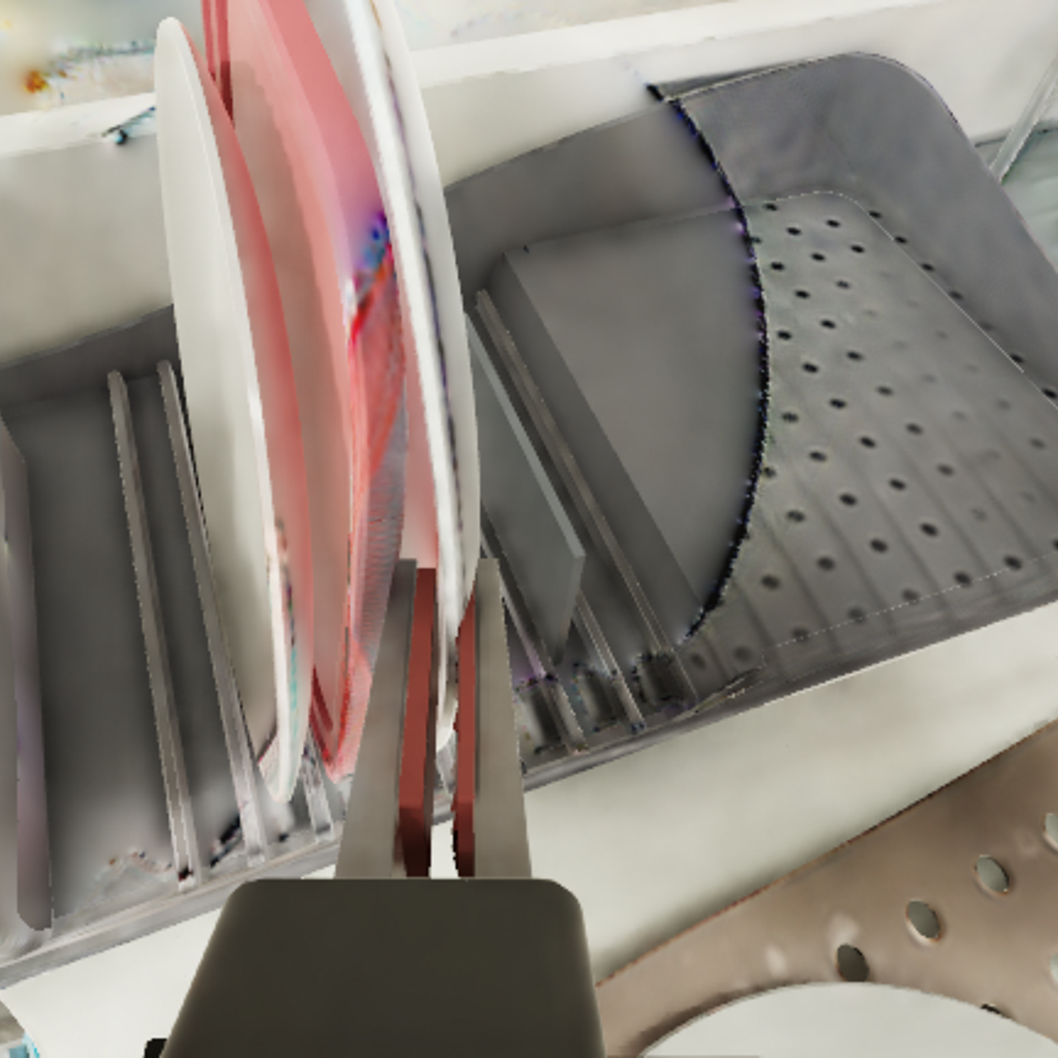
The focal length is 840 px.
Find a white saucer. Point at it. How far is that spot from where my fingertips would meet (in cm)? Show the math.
Where the fingertips would meet: at (447, 612), depth ≈ 14.0 cm
White saucer: at (209, 243), depth ≈ 23.1 cm
Forward = object depth - fingertip depth = 23.1 - 14.0 = 9.1 cm
Right of the fingertips ≈ -6.9 cm
Down from the fingertips ≈ -9.2 cm
Straight-line distance = √(forward² + right² + down²) = √(9.1² + (-6.9)² + (-9.2)²) = 14.7 cm
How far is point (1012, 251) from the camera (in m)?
0.31
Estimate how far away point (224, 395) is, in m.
0.26
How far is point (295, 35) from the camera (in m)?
0.12
